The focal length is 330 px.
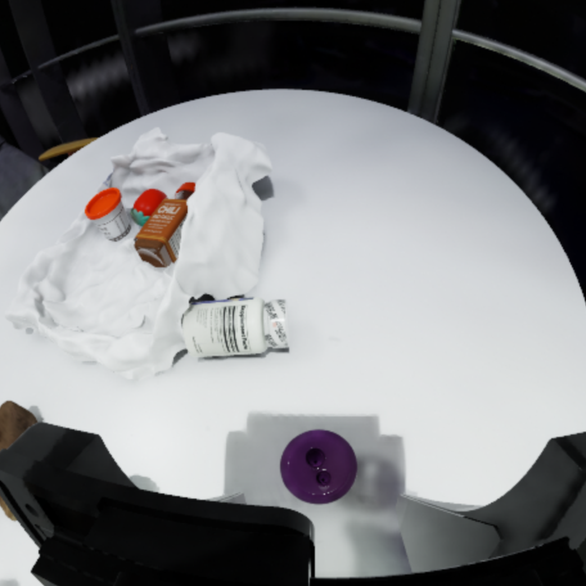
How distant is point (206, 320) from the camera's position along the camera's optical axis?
0.821ft

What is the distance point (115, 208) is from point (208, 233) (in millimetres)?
160

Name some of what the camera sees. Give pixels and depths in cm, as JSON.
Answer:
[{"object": "orange-red lid container", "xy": [116, 225], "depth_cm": 36.3}, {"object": "white plastic bottle", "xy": [210, 323], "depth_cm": 24.9}]

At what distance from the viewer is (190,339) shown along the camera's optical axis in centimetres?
25.0

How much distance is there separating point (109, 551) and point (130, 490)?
10mm

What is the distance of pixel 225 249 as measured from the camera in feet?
0.970

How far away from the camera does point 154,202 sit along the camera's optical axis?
0.361m

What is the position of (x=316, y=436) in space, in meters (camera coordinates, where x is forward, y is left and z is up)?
(0.176, -0.013, -0.082)

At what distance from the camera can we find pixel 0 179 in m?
0.984

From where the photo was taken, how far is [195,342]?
0.822 ft

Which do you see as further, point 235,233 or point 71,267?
point 71,267

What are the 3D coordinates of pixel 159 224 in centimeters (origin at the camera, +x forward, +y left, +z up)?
(32.6, 14.1, 7.5)

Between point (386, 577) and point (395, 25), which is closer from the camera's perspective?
point (386, 577)

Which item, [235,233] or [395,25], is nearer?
[235,233]

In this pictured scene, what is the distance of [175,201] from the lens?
347mm

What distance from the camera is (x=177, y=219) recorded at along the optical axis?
330 mm

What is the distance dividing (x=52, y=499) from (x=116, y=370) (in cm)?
26.0

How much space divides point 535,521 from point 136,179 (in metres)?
0.486
